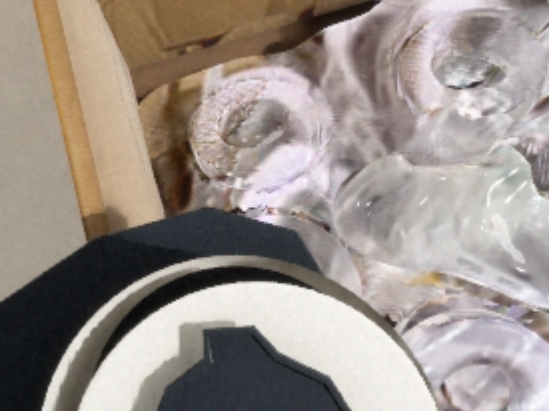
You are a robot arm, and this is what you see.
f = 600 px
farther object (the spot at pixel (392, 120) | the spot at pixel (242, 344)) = spot at pixel (392, 120)
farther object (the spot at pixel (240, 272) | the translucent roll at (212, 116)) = translucent roll at (212, 116)
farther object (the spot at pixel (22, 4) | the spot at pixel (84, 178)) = spot at pixel (22, 4)
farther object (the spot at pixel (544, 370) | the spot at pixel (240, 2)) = spot at pixel (240, 2)
